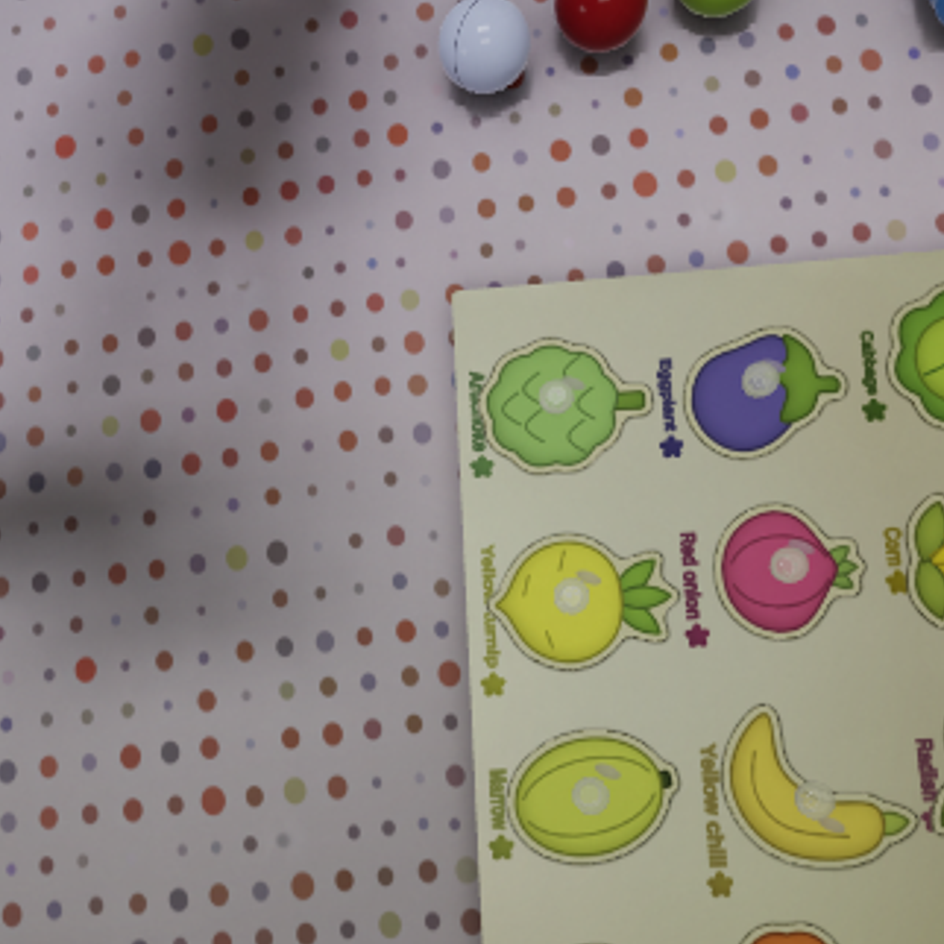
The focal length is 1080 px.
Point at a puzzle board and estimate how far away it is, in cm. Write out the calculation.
Position in the image: (857, 461)
Edge pixels: (801, 261), (834, 943)
Apparent size = √((834 − 801)² + (943 − 261)²) = 683 px
Physical size ≈ 23.7 cm
Depth = focal length × physical size ÷ apparent size = 1080 × 23.7 ÷ 683 = 37.5 cm
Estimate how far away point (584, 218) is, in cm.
41.5
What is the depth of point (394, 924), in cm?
37.8
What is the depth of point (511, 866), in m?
0.37
